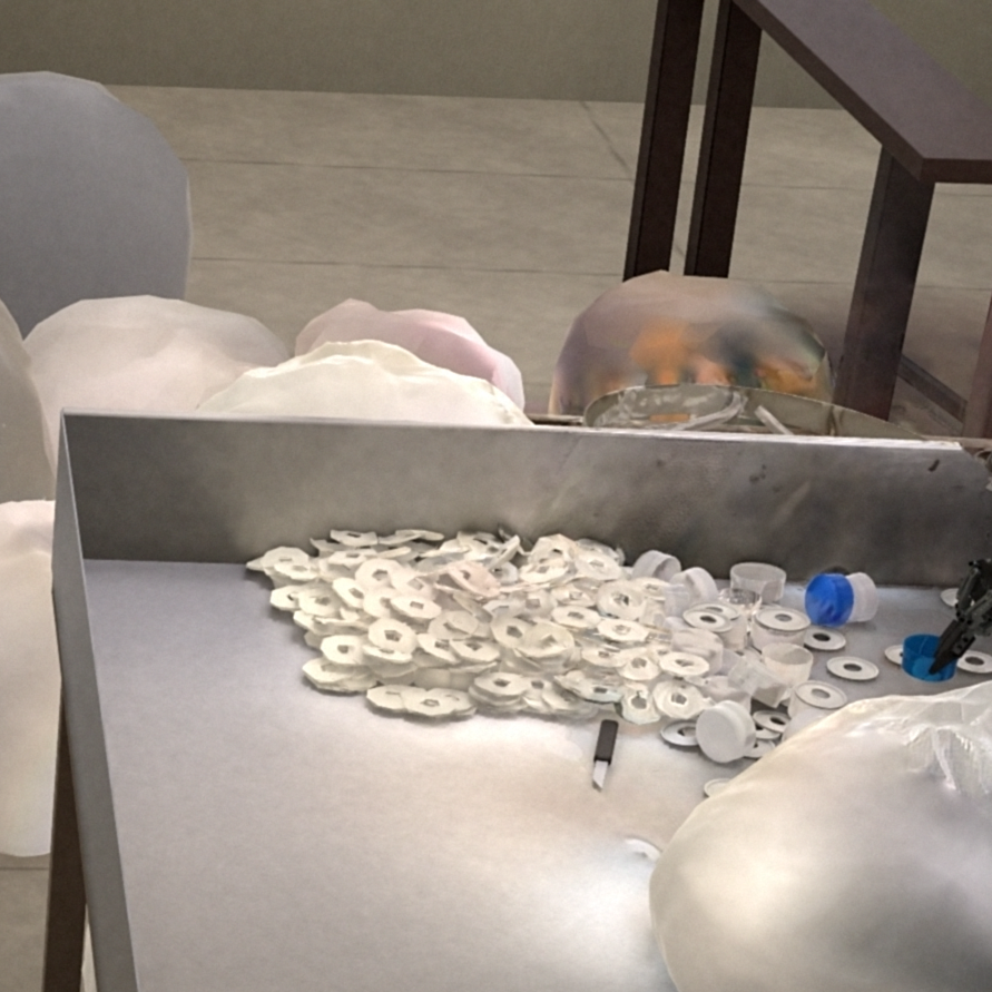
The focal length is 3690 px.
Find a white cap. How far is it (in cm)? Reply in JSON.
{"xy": [765, 678], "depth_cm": 377.2}
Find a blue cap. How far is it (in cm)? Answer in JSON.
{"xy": [923, 644], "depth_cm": 385.1}
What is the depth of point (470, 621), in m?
3.81
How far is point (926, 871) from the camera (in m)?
3.23
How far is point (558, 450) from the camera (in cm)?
400.5
